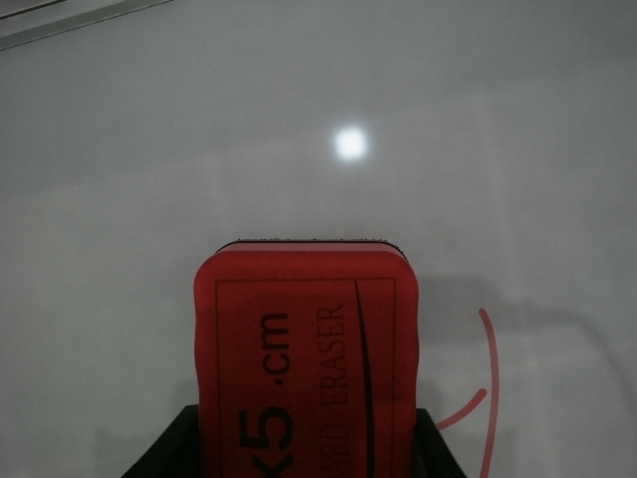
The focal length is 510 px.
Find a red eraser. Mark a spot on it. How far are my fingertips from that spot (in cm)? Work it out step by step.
Where the fingertips would meet: pixel (310, 433), depth ~ 14.4 cm
Red eraser: pixel (346, 346), depth ~ 12.7 cm
Forward = object depth - fingertip depth = 12.7 - 14.4 = -1.7 cm
Right of the fingertips ~ 1.0 cm
Down from the fingertips ~ -2.8 cm
Straight-line distance = sqrt(forward**2 + right**2 + down**2) = sqrt((-1.7)**2 + 1.0**2 + (-2.8)**2) = 3.4 cm
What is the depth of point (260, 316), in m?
0.126
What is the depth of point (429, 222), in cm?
20.4
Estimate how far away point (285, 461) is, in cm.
13.0
